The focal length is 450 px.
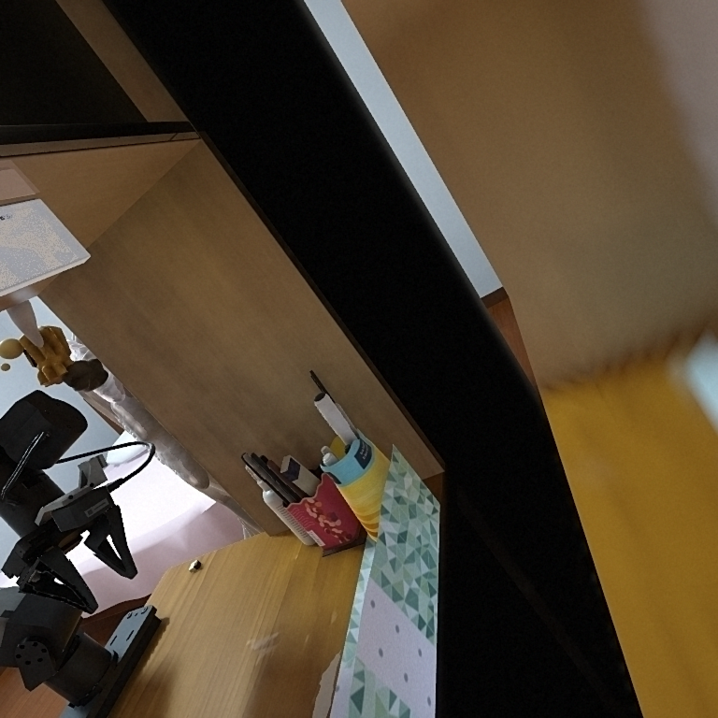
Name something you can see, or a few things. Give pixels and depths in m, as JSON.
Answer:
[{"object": "eraser", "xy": [309, 486], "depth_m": 0.525}, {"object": "pen", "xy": [327, 409], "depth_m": 0.443}]

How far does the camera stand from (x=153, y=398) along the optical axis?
23.04 inches

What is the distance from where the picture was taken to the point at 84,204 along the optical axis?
36.8 cm

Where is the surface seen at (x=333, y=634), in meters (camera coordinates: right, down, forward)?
(-0.026, 0.280, 0.454)

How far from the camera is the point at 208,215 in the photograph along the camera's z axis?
17.82 inches

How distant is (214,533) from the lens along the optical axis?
1.70 m

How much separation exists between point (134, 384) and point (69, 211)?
0.895ft

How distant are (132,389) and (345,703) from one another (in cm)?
43.3

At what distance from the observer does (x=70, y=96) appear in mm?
331

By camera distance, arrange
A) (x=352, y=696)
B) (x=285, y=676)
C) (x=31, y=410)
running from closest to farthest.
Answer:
(x=352, y=696)
(x=285, y=676)
(x=31, y=410)

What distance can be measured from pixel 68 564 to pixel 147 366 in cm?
22.9

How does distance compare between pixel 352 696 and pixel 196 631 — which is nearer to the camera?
pixel 352 696

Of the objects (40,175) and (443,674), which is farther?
(443,674)

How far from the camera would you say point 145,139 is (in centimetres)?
38.7

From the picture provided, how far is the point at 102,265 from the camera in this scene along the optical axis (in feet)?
1.65

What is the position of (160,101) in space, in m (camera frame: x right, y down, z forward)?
(-0.182, -0.236, 0.409)

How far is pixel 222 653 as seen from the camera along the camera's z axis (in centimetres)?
53.0

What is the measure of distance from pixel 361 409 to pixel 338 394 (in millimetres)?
32
